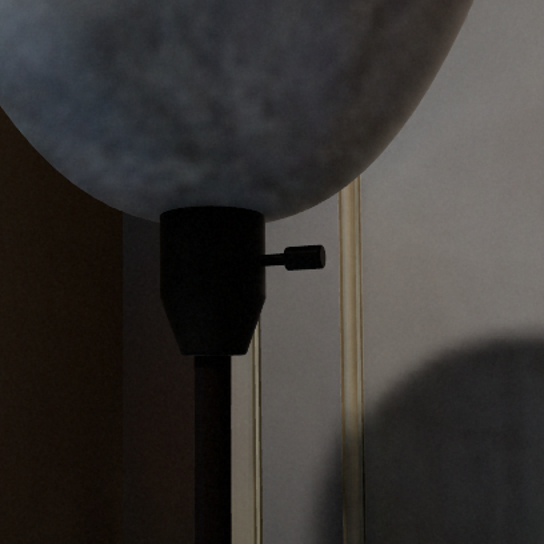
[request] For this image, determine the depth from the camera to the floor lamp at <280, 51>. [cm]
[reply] 24.7 cm
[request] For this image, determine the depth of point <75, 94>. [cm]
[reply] 26.1 cm
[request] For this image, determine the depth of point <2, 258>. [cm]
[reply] 79.5 cm
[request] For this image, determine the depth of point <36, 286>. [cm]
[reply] 82.0 cm
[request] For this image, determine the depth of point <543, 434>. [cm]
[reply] 52.4 cm
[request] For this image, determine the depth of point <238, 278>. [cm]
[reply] 29.7 cm
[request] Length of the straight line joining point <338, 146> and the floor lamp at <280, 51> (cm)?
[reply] 4.9 cm
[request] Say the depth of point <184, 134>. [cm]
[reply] 26.1 cm
